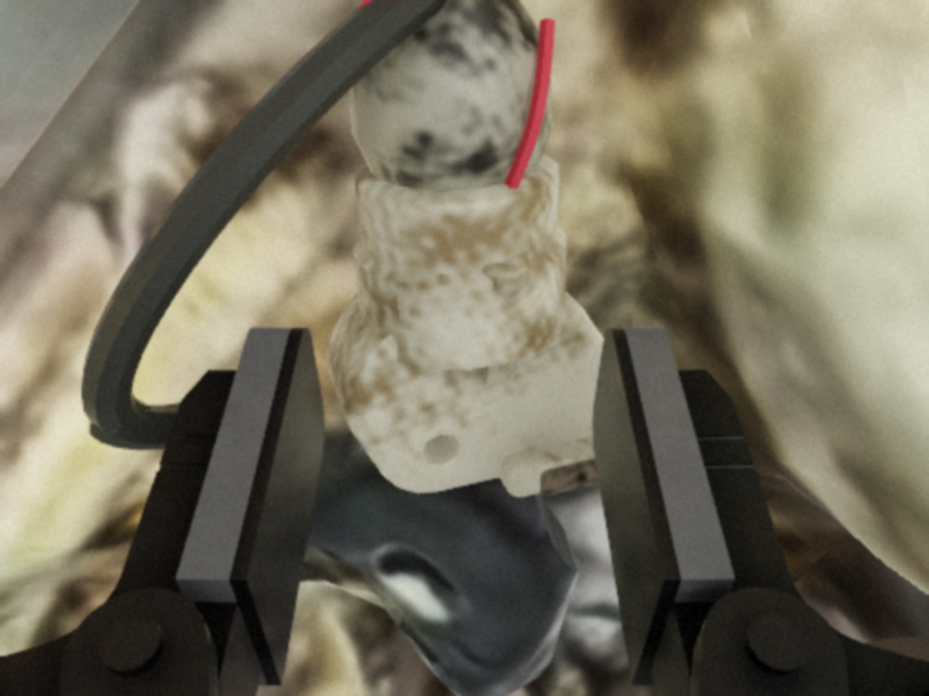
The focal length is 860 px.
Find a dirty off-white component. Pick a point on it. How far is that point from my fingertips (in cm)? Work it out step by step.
Where the fingertips would meet: pixel (457, 407), depth ≈ 10.9 cm
Dirty off-white component: pixel (505, 397), depth ≈ 13.1 cm
Ahead = object depth − fingertip depth = 13.1 − 10.9 = 2.2 cm
Right of the fingertips ≈ 0.7 cm
Down from the fingertips ≈ 0.0 cm
Total distance = √(ahead² + right² + down²) = √(2.2² + 0.7² + 0.0²) = 2.3 cm
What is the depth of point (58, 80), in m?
0.111
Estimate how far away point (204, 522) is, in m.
0.084
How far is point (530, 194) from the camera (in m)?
0.113
